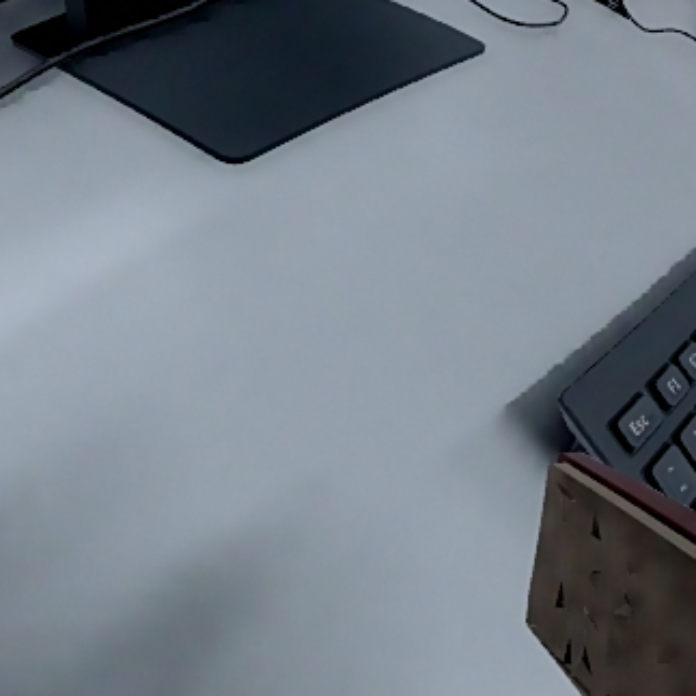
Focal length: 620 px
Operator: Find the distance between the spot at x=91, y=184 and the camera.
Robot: That's 23.5 centimeters.
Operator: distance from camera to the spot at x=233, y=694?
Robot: About 13.3 centimeters from the camera.
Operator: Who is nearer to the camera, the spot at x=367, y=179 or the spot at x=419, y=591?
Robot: The spot at x=419, y=591.
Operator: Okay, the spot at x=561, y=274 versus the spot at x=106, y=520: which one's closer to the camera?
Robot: the spot at x=106, y=520
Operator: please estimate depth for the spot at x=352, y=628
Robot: That's 14.9 centimeters.
